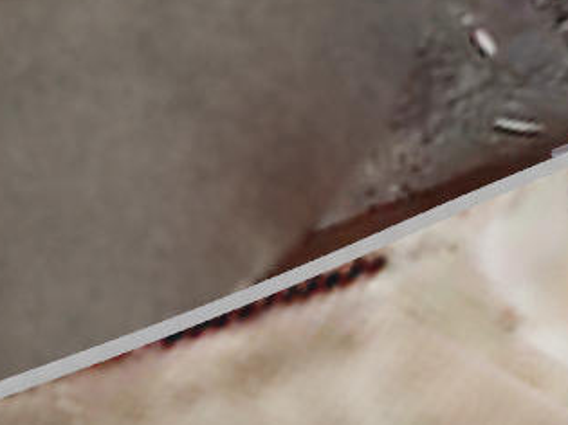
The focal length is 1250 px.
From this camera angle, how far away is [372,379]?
0.12 meters

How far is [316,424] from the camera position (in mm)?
125

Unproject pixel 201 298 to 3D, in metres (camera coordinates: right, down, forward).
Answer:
(-0.063, 0.066, 0.956)

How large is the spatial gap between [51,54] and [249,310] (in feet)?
2.81

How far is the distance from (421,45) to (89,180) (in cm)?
27.2

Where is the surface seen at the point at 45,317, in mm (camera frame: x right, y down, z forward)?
(-182, 81, 958)

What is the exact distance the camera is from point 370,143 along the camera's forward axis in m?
0.95

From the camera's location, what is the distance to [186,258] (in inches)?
37.61

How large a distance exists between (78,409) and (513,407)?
44 mm

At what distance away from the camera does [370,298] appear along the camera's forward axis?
0.12m

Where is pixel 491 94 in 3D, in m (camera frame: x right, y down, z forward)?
(0.157, -0.090, 0.949)

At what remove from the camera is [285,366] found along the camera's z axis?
0.12 m

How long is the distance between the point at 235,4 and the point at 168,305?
0.23 m

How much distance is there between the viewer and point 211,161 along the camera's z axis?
95.4cm

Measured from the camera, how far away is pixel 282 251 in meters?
0.95

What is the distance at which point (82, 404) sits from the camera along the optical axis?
126mm

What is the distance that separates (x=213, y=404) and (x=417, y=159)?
2.738ft
